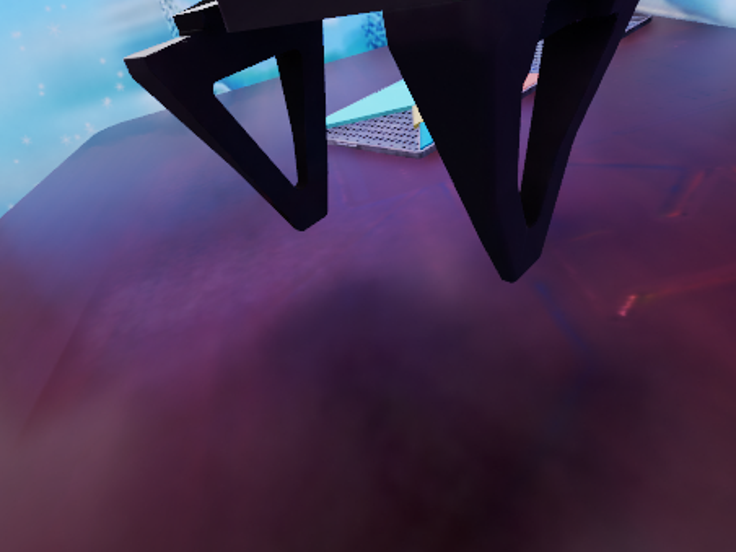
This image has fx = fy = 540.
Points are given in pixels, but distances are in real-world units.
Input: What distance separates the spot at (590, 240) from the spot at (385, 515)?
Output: Straight line: 13.7 cm.
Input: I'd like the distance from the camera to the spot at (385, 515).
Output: I'd say 13.8 cm.
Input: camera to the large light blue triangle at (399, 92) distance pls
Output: I'd say 45.6 cm.
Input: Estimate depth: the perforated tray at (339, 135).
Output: Approximately 40.7 cm.
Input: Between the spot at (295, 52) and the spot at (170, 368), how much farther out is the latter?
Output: Around 2.9 cm, I think.
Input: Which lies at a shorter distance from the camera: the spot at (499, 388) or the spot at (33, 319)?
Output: The spot at (499, 388), it seems.
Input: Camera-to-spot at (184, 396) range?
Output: Roughly 19.6 cm.
